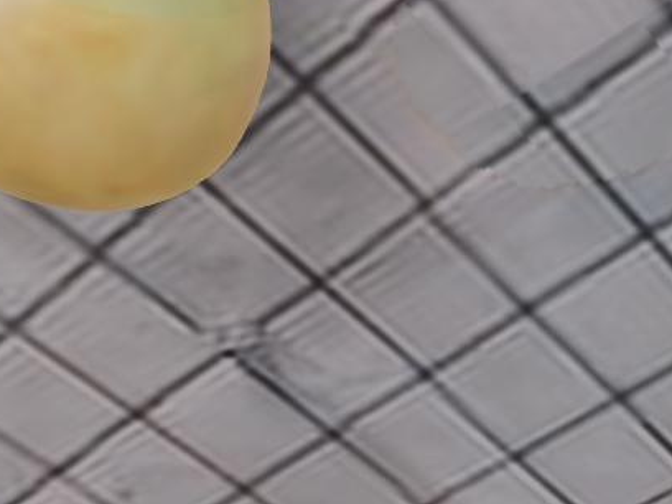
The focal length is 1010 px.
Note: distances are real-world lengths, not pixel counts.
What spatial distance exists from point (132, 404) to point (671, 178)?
0.553ft

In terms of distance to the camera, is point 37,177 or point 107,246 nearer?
point 37,177

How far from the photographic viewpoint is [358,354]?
0.299m

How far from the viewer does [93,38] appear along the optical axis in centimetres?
16.4

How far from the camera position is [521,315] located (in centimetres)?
29.3

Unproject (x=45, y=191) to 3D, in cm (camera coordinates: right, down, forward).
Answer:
(-5.3, -1.1, 18.2)

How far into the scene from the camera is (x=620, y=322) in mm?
295

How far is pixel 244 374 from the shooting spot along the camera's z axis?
11.91 inches

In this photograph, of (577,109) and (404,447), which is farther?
(404,447)

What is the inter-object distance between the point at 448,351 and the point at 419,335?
0.037 ft

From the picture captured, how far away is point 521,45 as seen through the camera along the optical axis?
9.60 inches

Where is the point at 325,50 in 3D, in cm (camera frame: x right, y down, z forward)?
(-0.3, -4.9, 24.3)

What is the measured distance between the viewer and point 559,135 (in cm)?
25.9

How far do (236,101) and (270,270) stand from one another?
99 millimetres

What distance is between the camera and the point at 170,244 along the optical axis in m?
0.274

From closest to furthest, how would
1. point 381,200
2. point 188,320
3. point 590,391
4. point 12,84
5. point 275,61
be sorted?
point 12,84 < point 275,61 < point 381,200 < point 188,320 < point 590,391

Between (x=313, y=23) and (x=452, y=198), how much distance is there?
61 millimetres

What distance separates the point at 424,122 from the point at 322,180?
31 mm

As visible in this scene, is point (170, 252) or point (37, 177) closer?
point (37, 177)

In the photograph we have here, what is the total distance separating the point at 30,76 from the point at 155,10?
0.024 meters

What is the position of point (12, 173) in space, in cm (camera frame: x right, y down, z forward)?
(-5.8, -1.4, 17.9)

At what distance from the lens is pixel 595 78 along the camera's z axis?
0.250 m

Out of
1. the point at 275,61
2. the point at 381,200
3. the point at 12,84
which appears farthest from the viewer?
the point at 381,200
